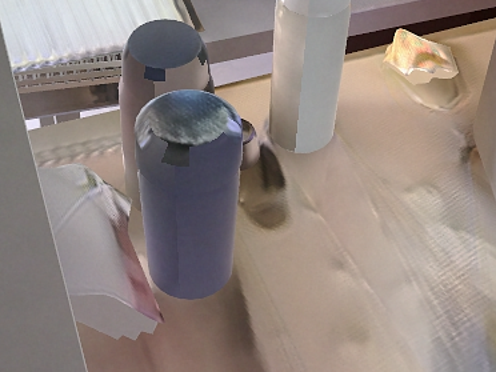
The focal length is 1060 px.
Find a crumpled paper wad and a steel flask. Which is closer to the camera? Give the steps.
Crumpled paper wad: at (436, 56), depth ≈ 111.6 cm
Steel flask: at (318, 27), depth ≈ 92.1 cm
Depths: 92.1 < 111.6
Answer: steel flask
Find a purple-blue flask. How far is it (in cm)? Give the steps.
Pixel: (196, 243)
Edges: (140, 194), (238, 194)
Size in the image = 238 - 140 = 98 px
True size ≈ 7.9 cm
Distance = focal length · true size / size in the image = 1060 · 7.9 / 98 = 85.4 cm
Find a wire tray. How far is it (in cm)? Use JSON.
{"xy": [114, 72], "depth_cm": 112.1}
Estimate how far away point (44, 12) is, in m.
1.094
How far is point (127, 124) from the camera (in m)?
0.916
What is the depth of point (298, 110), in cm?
100.1
